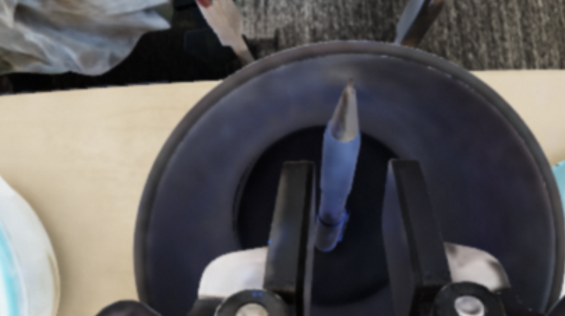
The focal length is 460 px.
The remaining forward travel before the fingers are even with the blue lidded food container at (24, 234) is 2.7 in.
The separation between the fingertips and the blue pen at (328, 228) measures 3.6 in.
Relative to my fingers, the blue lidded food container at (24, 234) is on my left.
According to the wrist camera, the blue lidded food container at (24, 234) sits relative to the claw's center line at 3.9 in down.
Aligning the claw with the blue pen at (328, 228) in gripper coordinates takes 0.1 in left and 2.8 in down.
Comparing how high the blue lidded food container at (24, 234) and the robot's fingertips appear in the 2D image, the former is lower.
